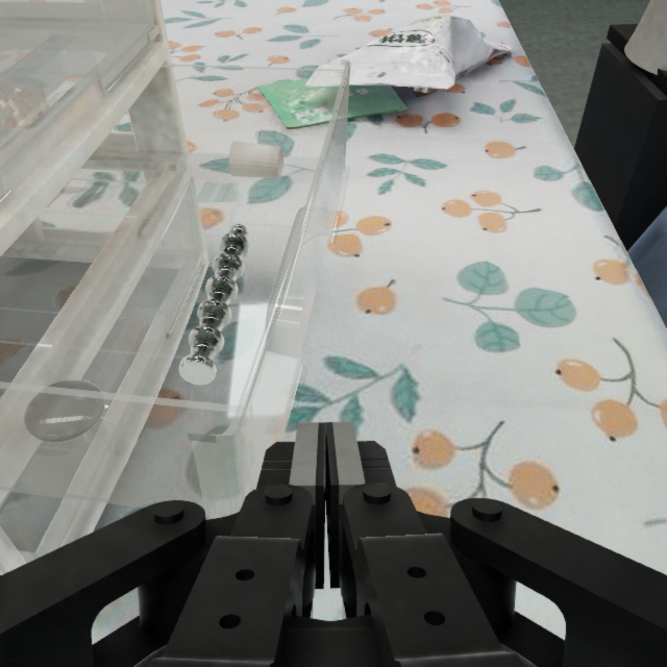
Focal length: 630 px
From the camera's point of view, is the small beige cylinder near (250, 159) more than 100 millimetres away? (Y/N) Y
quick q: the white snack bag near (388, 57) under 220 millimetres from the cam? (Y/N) N
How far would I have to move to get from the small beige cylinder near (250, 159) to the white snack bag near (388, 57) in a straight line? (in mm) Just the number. 268
